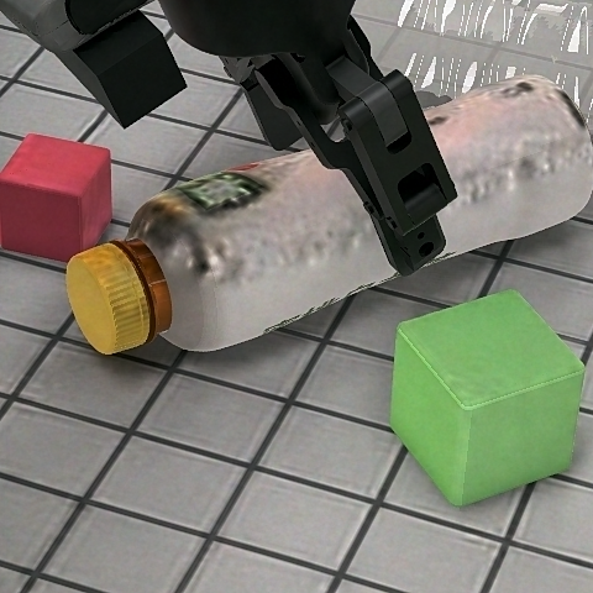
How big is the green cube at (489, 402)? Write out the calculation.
Actual size ~ 6.8 cm
Edges: (457, 305), (517, 486)
Size in the image = sqrt((517 - 457)**2 + (486 - 305)**2) = 191 px
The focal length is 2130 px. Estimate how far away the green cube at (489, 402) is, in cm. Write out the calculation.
Distance from the camera = focal length * actual size / size in the image = 2130 * 6.8 / 191 = 75.8 cm
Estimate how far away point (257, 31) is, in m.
0.71
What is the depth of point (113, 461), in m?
0.76
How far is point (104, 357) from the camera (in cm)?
80.0
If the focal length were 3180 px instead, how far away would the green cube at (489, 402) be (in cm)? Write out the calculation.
Distance from the camera = focal length * actual size / size in the image = 3180 * 6.8 / 191 = 113.2 cm
